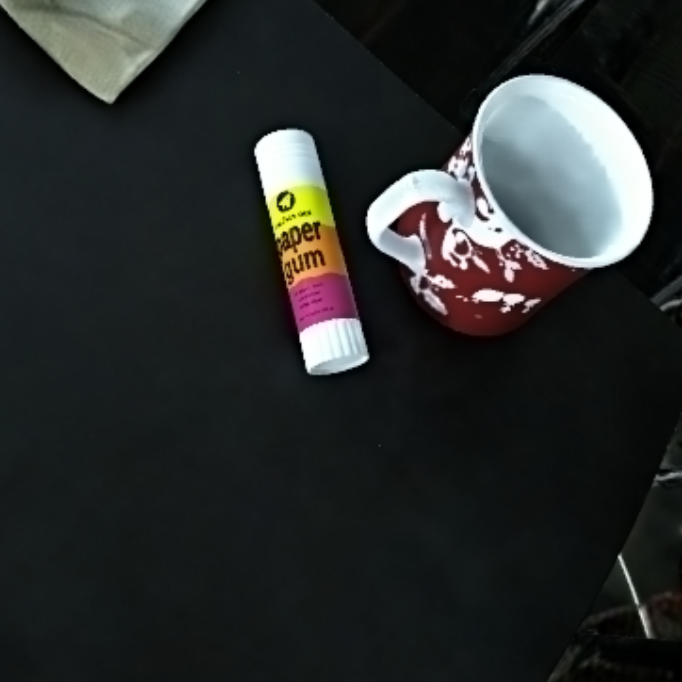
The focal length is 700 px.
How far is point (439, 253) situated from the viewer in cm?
34.6

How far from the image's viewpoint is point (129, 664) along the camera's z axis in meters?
0.282

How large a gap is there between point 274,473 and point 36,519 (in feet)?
0.332

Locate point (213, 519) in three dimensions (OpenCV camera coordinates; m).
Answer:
(-0.057, 0.080, 0.312)

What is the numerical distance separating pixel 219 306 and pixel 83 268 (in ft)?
0.203

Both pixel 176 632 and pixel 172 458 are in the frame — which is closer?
pixel 176 632

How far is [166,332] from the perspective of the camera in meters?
0.335

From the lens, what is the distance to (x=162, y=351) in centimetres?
33.1

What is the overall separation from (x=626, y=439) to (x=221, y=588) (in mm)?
243

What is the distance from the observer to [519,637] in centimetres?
33.4

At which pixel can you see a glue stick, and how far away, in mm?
(298, 223), 342 mm

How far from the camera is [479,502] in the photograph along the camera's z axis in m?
0.353

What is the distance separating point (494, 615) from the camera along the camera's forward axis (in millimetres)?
335

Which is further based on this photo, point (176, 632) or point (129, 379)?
point (129, 379)

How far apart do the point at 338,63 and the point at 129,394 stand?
0.225m

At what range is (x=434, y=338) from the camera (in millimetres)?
377

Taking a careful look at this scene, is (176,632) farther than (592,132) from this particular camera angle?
No

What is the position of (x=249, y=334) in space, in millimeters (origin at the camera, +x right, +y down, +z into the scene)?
(-44, -2, 346)
